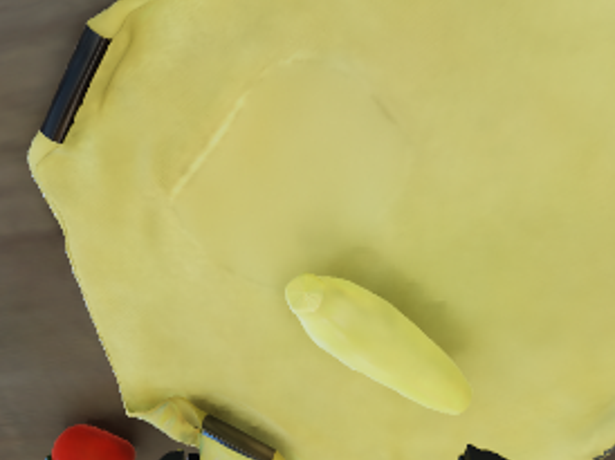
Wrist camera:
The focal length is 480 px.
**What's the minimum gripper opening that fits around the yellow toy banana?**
1.2 inches

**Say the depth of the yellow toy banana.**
7.7 inches

